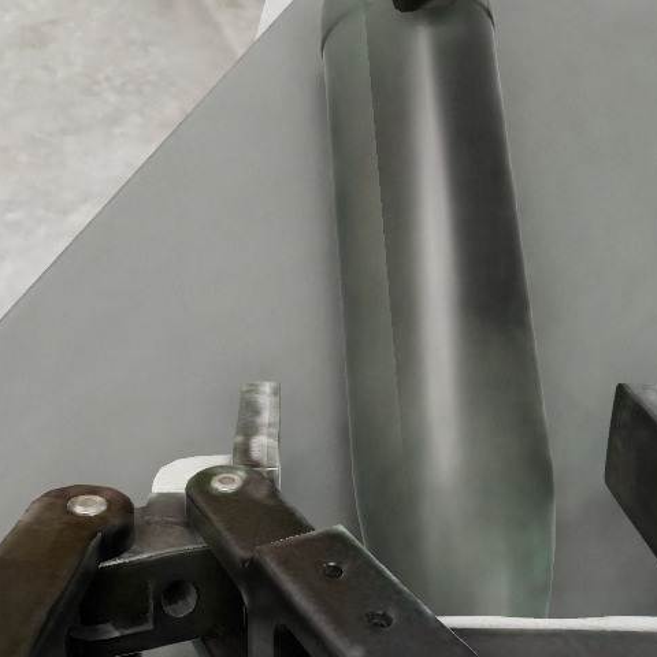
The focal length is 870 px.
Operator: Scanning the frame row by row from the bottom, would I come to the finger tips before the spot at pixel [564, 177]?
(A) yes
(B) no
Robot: (A) yes
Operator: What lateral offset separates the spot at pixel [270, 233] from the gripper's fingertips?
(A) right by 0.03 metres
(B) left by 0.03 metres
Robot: (B) left by 0.03 metres
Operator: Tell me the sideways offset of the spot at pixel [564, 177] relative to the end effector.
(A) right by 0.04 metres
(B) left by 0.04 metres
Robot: (A) right by 0.04 metres
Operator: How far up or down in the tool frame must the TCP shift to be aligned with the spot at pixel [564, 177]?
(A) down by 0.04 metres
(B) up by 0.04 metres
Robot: (B) up by 0.04 metres
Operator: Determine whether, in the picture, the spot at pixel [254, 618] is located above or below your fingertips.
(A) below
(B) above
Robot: (A) below
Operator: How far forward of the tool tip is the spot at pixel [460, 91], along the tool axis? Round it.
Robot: 0.03 metres
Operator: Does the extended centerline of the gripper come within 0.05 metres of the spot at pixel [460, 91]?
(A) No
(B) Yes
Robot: (A) No
